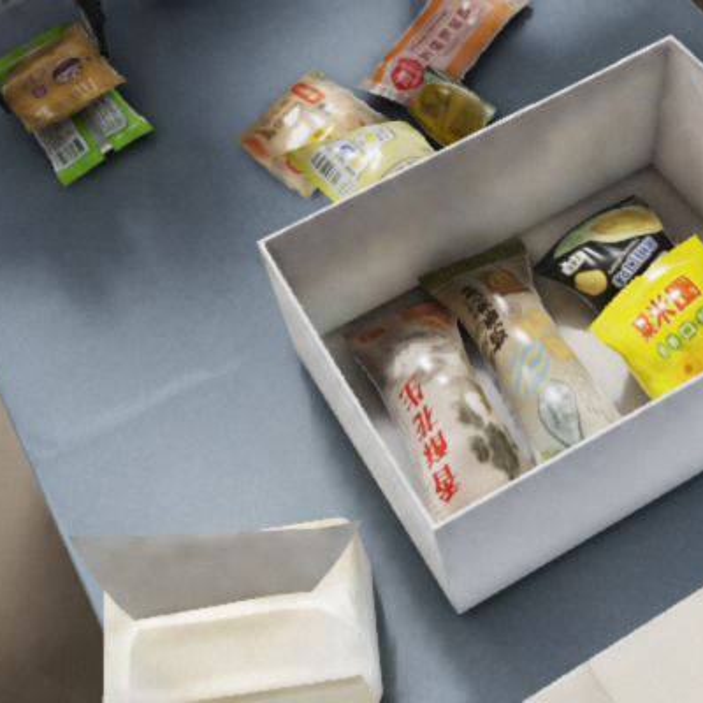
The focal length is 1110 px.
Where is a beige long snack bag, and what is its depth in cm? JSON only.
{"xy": [543, 361], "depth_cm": 68.1}
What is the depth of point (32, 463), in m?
0.719
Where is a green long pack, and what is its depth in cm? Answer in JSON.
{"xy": [101, 116], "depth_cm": 84.6}
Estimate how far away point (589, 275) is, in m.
0.704
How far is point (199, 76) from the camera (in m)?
0.877
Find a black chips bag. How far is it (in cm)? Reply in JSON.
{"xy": [591, 252], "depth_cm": 70.7}
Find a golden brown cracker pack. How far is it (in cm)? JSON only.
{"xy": [64, 90], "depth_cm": 84.0}
